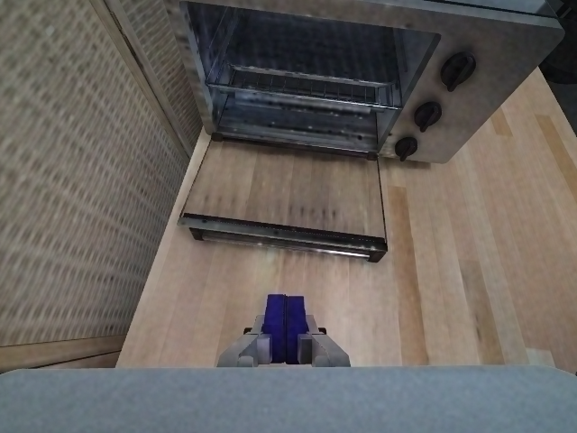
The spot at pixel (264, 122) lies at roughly 40 cm from the camera.
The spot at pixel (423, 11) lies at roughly 22 cm from the camera.
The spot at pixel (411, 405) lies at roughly 6 cm from the camera.
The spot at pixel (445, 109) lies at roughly 30 cm from the camera.
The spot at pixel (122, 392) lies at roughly 6 cm from the camera.
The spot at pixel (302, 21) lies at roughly 39 cm from the camera.
